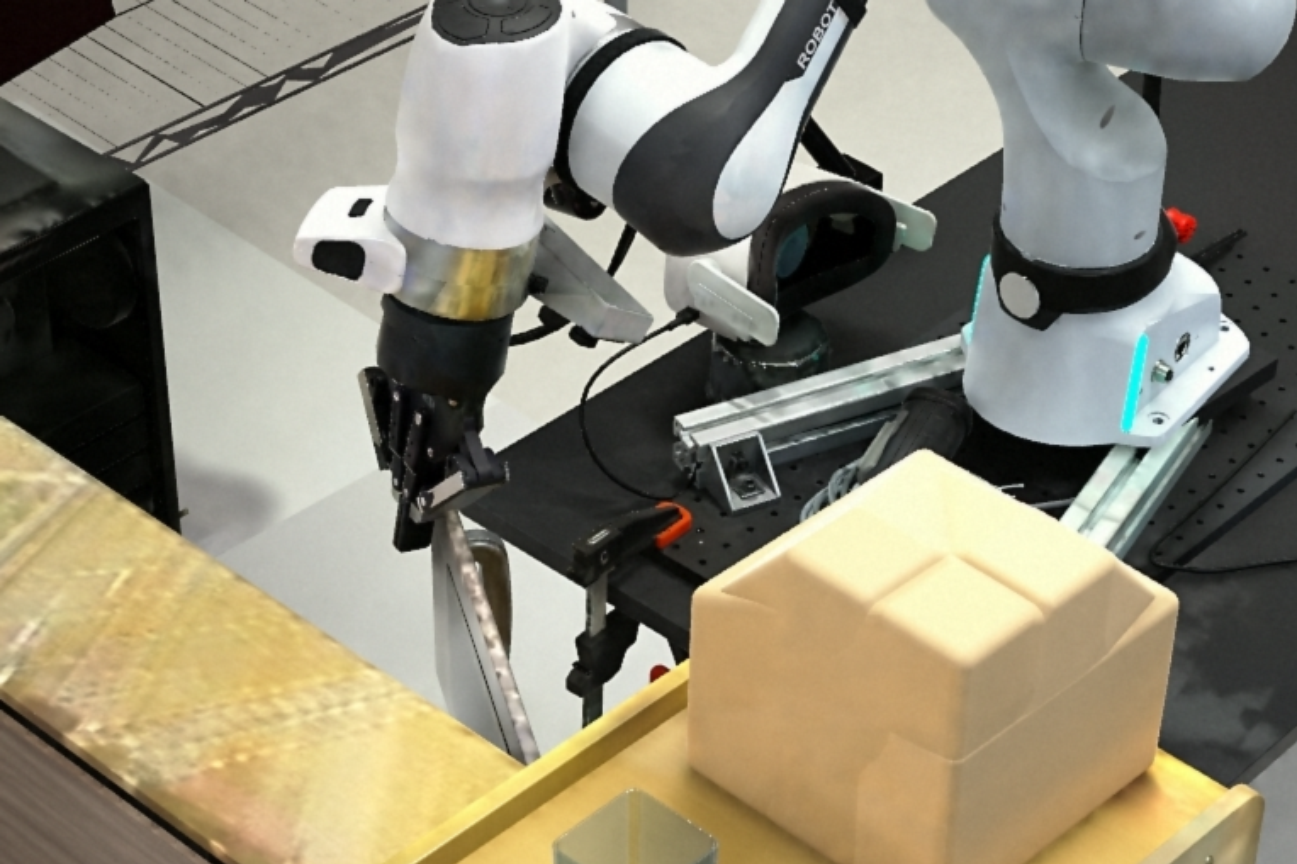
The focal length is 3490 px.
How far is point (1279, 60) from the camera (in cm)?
302.4
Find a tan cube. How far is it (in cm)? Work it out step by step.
Location: (980, 712)
Opposite edges: (811, 846), (1035, 508)
Apparent size = sqrt((1035 - 811)**2 + (846 - 508)**2) = 405 px
Actual size ~ 21.0 cm
Distance from the camera = focal length * actual size / apparent size = 3490 * 21.0 / 405 = 181.0 cm
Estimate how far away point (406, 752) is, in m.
1.848
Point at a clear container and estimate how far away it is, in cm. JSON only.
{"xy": [637, 839], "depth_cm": 170.8}
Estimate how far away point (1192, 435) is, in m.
2.518
